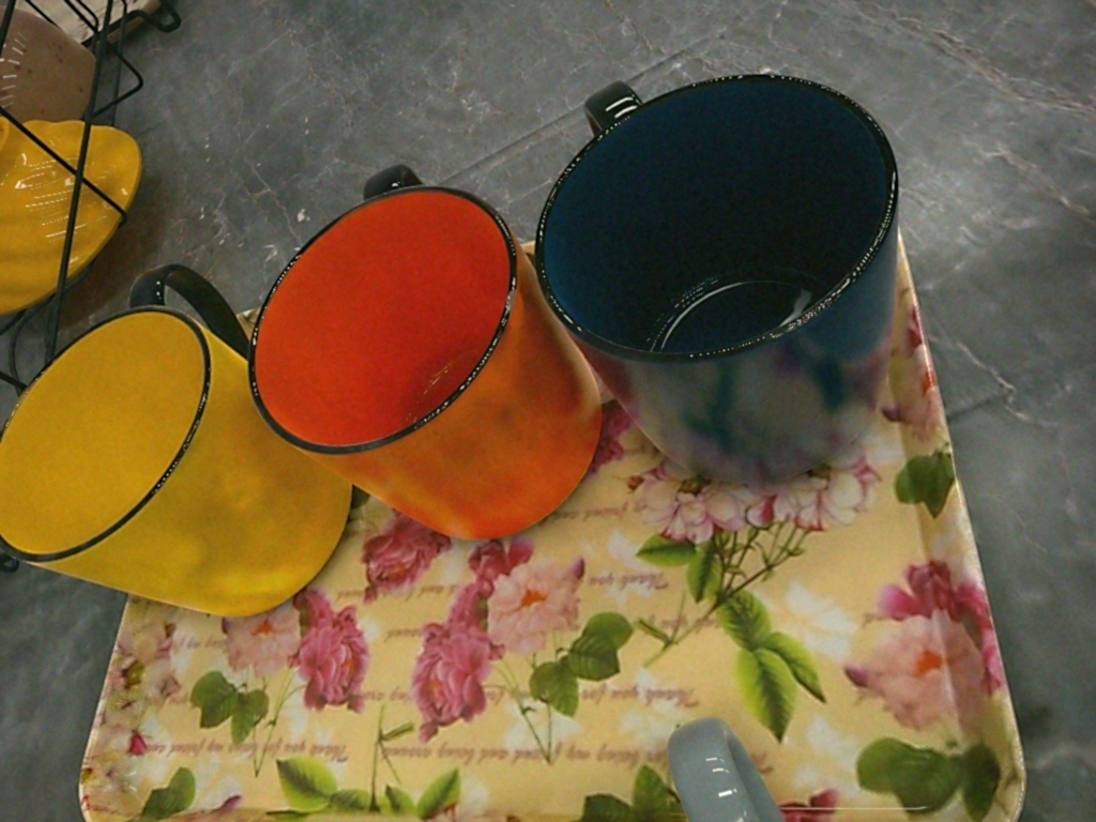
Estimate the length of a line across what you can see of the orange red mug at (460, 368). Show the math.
Real size ≈ 11.5 cm
Edge pixels: (290, 260), (594, 453)
Size in the image = √((594 − 290)² + (453 − 260)²) = 360 px
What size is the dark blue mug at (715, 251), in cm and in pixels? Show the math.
Real size ≈ 11.2 cm
Edge pixels: (708, 477), (721, 77)
Size in the image = √((721 − 708)² + (477 − 77)²) = 400 px
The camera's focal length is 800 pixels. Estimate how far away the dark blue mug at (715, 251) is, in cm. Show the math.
Depth = focal length × real size ÷ size in the image = 800 × 11.2 ÷ 400 = 22.4 cm
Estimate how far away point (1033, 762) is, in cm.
19.7
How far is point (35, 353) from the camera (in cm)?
44.6
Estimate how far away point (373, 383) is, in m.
0.29
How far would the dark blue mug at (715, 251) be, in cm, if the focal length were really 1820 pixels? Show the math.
Depth = focal length × real size ÷ size in the image = 1820 × 11.2 ÷ 400 = 51.0 cm
